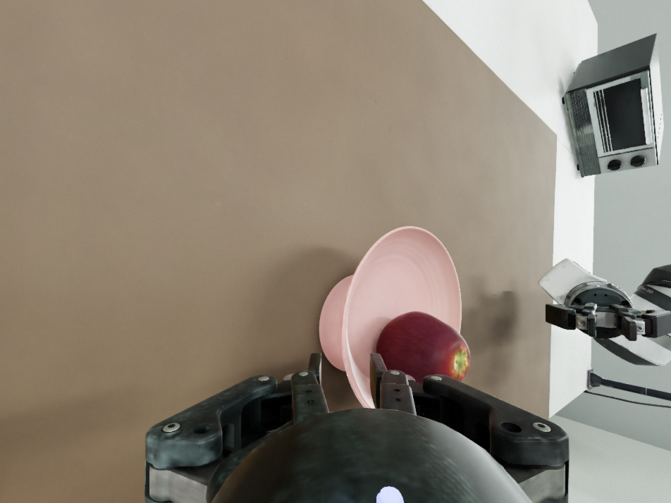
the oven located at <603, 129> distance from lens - 95.0 cm
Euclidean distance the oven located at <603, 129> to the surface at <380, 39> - 88.5 cm
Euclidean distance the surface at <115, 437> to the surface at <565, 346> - 114.9 cm
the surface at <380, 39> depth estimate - 43.9 cm
